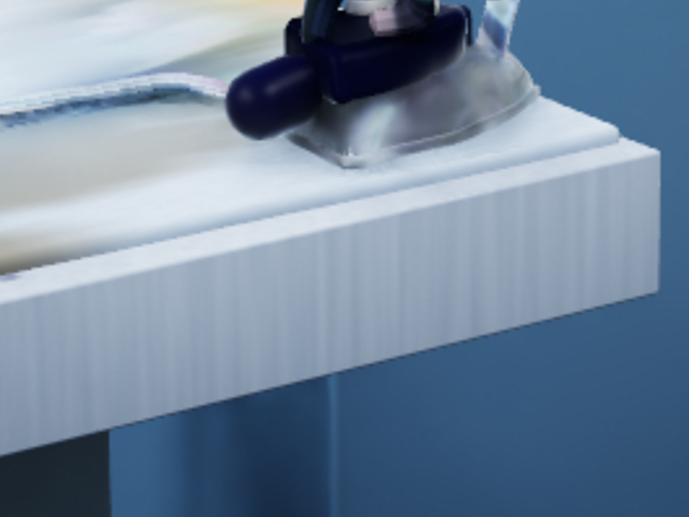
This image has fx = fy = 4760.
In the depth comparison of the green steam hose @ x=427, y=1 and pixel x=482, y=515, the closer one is the green steam hose @ x=427, y=1.
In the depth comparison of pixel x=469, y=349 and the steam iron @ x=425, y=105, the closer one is the steam iron @ x=425, y=105.
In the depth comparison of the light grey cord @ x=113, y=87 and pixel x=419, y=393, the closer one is the light grey cord @ x=113, y=87.
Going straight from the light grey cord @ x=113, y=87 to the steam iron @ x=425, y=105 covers 0.23 metres.
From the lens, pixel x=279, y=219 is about 2.97 metres away.
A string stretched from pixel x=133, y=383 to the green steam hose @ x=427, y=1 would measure 0.33 metres.
